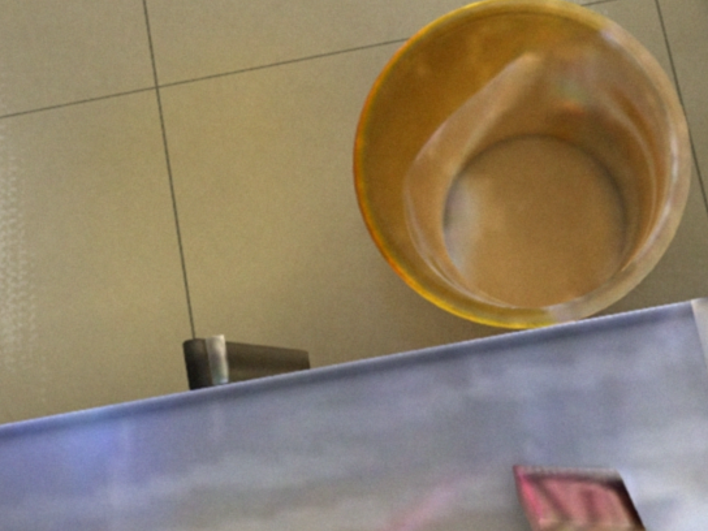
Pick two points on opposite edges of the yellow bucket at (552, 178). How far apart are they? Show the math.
Actual span ≈ 29.2 cm
Opposite edges: (353, 162), (691, 162)
Apparent span = 691 - 353 = 338 px
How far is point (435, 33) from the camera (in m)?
1.01
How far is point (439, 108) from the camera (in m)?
1.11
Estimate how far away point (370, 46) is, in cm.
133.0
